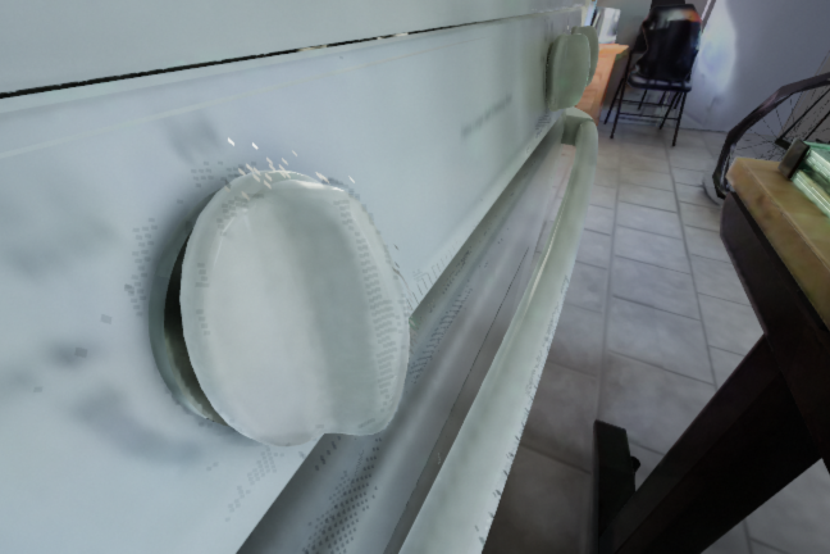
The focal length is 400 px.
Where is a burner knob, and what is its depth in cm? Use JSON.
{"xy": [272, 254], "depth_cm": 6.4}
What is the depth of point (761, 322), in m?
0.393
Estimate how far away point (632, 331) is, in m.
1.317
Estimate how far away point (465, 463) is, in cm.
11.9
